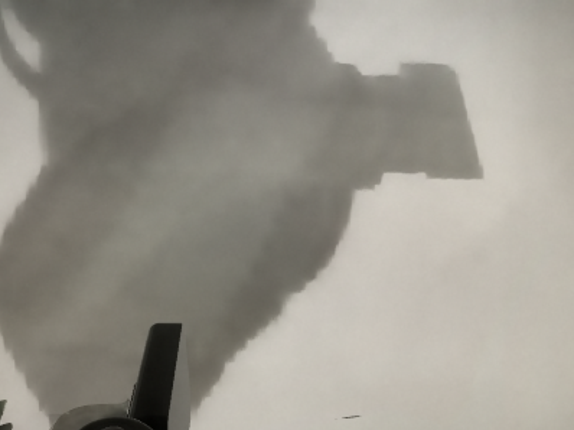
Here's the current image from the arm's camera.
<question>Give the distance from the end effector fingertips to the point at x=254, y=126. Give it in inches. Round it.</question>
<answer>About 8 in straight-line.</answer>
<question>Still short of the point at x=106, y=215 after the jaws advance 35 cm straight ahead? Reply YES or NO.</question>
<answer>NO</answer>
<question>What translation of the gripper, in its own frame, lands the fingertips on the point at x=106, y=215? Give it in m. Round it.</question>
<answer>It's 0.09 m to the left, 0.03 m down and 0.17 m forward.</answer>
